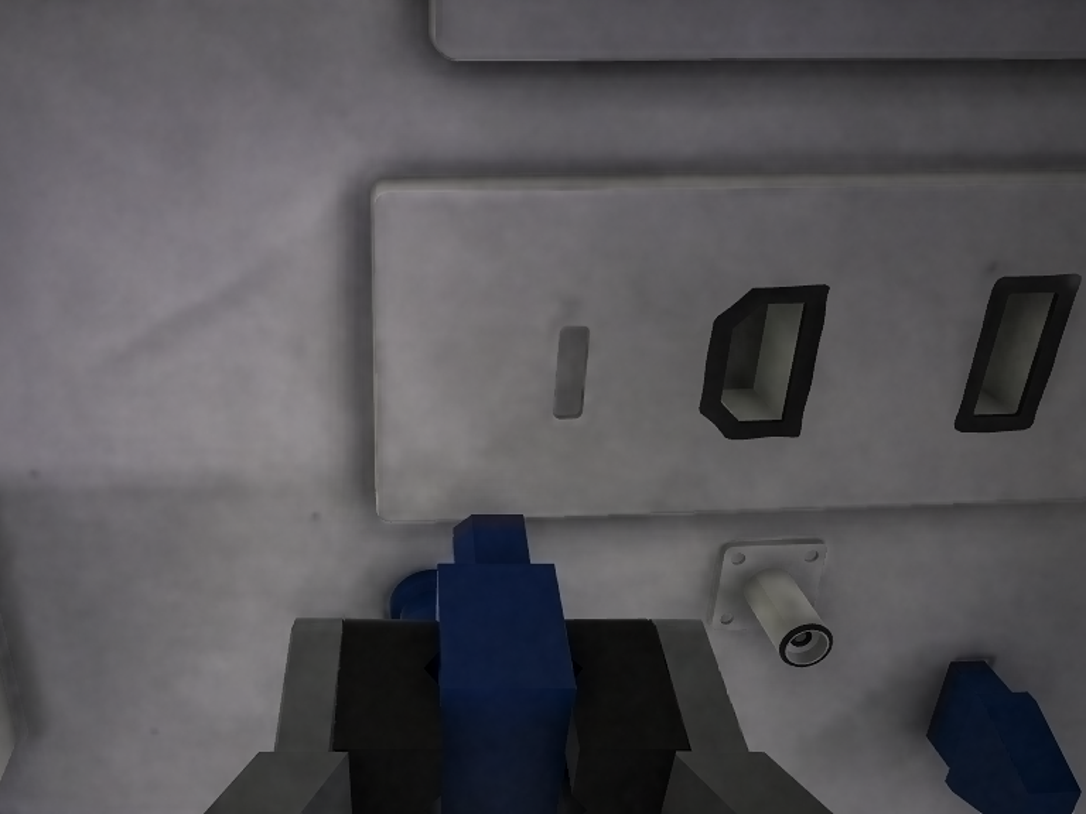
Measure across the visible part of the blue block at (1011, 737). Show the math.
Actual size ~ 1.9 cm
Edge pixels: (949, 768), (1046, 720)
Apparent size = sqrt((1046 - 949)**2 + (768 - 720)**2) = 108 px
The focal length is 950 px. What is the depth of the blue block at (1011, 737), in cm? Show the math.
Depth = focal length * actual size / apparent size = 950 * 1.9 / 108 = 16.7 cm
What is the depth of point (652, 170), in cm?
12.9
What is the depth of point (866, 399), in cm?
13.8
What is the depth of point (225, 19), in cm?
11.8
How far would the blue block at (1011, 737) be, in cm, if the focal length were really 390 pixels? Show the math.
Depth = focal length * actual size / apparent size = 390 * 1.9 / 108 = 6.9 cm
